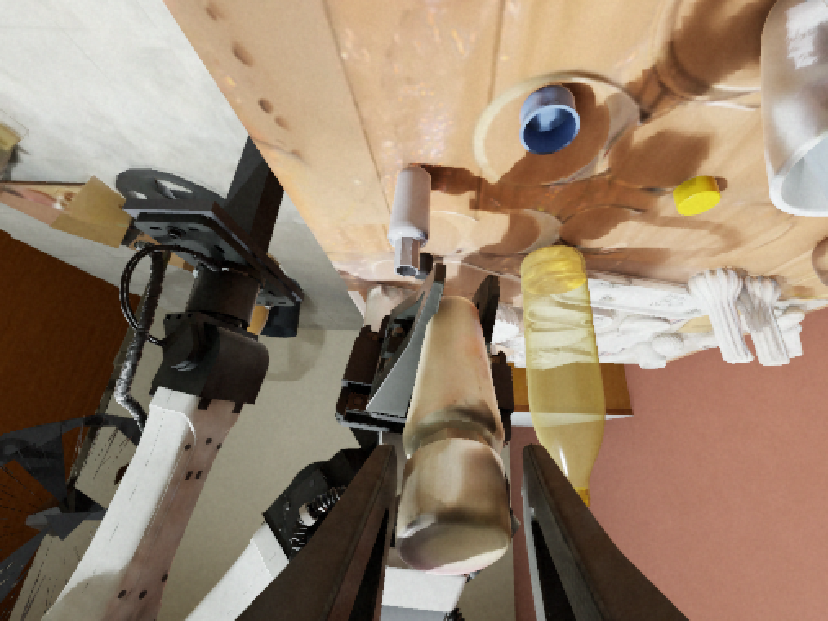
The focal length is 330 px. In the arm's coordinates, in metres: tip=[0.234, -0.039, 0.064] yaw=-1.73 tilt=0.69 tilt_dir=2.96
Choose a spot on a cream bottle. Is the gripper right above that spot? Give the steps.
Cream bottle: pixel (443, 378)
Spot straight below the gripper: (459, 443)
Error right in the picture ≈ -0.006 m
Error up in the picture ≈ -0.002 m
Picture right, in the arm's axes = (cos(yaw), sin(yaw)) = (cos(-1.73), sin(-1.73)) = (-0.159, -0.987)
Picture up, in the arm's axes = (-sin(yaw), cos(yaw)) = (0.987, -0.159)
Move = error right · picture right + error up · picture up = -0.006 · (-0.159, -0.987) + (-0.002) · (0.987, -0.159) = (-0.001, 0.006) m
Target = tip + move = (0.234, -0.039) + (-0.001, 0.006) = (0.233, -0.033) m
Distance to move = √((-0.001)² + 0.006²) = 0.006 m
Lined up (within 0.02 m)? 0.006 < 0.02, so yes
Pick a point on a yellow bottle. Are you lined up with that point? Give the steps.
Yellow bottle: pixel (554, 411)
Spot straight below the gripper: (459, 443)
Error right in the picture ≈ 0.084 m
Error up in the picture ≈ -0.193 m (as if seen from straight overhead; perspective puts the point's pixel above the landing spot)
Picture right, in the arm's axes = (cos(yaw), sin(yaw)) = (cos(-1.73), sin(-1.73)) = (-0.159, -0.987)
Picture up, in the arm's axes = (-sin(yaw), cos(yaw)) = (0.987, -0.159)
Move = error right · picture right + error up · picture up = 0.084 · (-0.159, -0.987) + (-0.193) · (0.987, -0.159) = (-0.204, -0.052) m
Target = tip + move = (0.234, -0.039) + (-0.204, -0.052) = (0.030, -0.091) m
Distance to move = √((-0.204)² + (-0.052)²) = 0.211 m
Lined up (within 0.02 m)? 0.211 ≥ 0.02, so no
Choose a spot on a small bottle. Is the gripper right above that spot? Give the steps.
Small bottle: pixel (412, 216)
Spot straight below the gripper: (459, 443)
Error right in the picture ≈ -0.033 m
Error up in the picture ≈ -0.082 m (as if seen from straight overhead; perspective puts the point's pixel above the landing spot)
Picture right, in the arm's axes = (cos(yaw), sin(yaw)) = (cos(-1.73), sin(-1.73)) = (-0.159, -0.987)
Picture up, in the arm's axes = (-sin(yaw), cos(yaw)) = (0.987, -0.159)
Move = error right · picture right + error up · picture up = -0.033 · (-0.159, -0.987) + (-0.082) · (0.987, -0.159) = (-0.076, 0.046) m
Target = tip + move = (0.234, -0.039) + (-0.076, 0.046) = (0.158, 0.007) m
Distance to move = √((-0.076)² + 0.046²) = 0.089 m
Lined up (within 0.02 m)? 0.089 ≥ 0.02, so no
